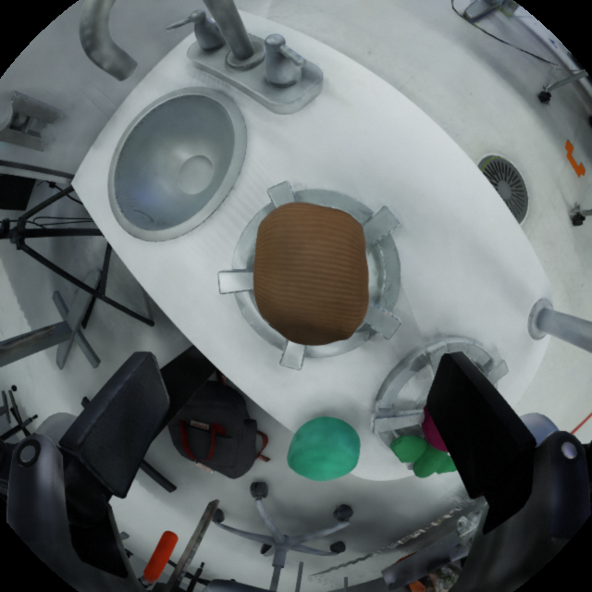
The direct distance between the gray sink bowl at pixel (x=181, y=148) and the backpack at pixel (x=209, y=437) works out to 77.4 cm.
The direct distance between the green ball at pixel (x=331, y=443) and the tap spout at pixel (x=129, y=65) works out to 30.8 cm.
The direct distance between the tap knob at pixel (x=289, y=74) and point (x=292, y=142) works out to 6.0 cm.
